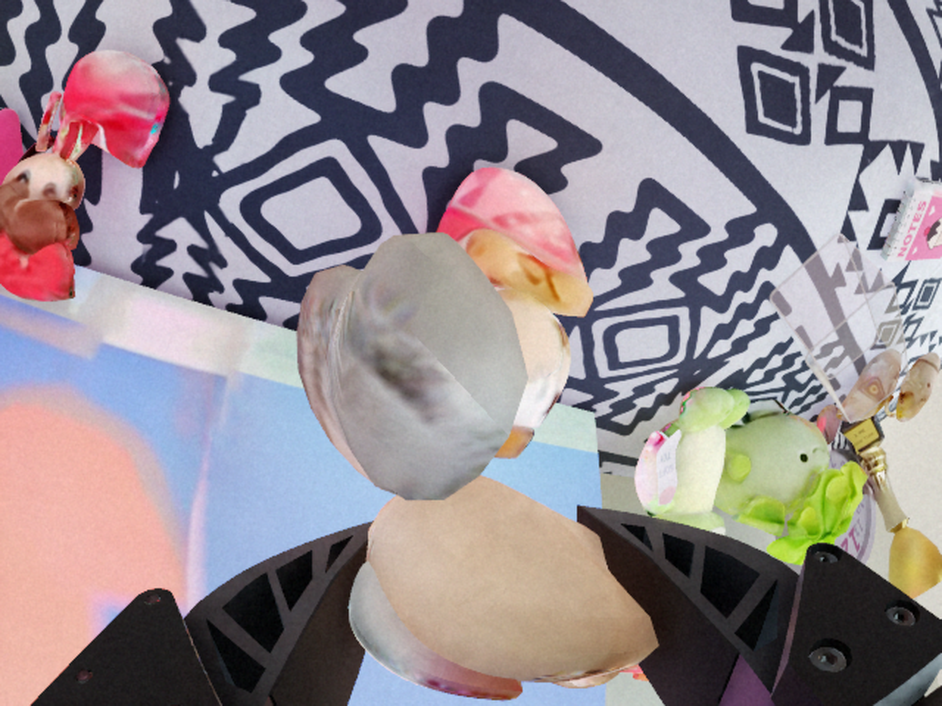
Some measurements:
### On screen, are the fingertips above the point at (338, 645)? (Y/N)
Y.

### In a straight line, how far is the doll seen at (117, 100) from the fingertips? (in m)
0.237 m.

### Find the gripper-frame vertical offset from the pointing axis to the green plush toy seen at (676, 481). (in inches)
Down: 3.6 in.

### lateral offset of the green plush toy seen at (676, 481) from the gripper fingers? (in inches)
Right: 7.3 in.

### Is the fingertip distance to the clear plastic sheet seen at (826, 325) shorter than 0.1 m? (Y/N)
N.

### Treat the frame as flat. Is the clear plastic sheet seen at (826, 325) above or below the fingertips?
Above.

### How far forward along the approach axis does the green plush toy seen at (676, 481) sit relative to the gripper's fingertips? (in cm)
22.7 cm.

